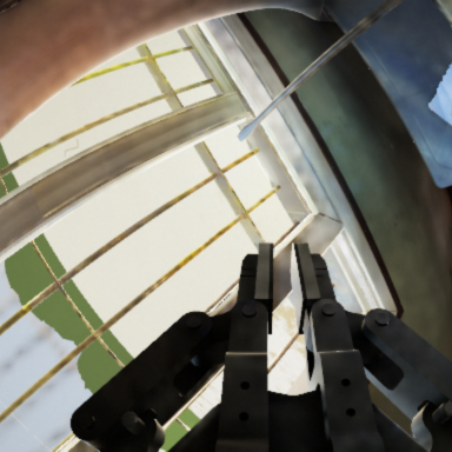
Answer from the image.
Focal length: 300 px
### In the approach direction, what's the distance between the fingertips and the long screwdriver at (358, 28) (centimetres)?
4.2 centimetres.

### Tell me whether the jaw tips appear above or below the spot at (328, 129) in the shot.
Below.

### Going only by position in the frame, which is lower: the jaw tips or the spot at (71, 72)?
The jaw tips.

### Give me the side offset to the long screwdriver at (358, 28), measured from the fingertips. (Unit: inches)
1.4 inches to the right.

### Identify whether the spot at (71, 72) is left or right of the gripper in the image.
Left.

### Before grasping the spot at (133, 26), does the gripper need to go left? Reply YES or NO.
YES.

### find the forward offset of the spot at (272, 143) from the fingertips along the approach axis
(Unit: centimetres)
40.1 centimetres.

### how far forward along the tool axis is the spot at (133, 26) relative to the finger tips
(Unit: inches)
8.2 inches.

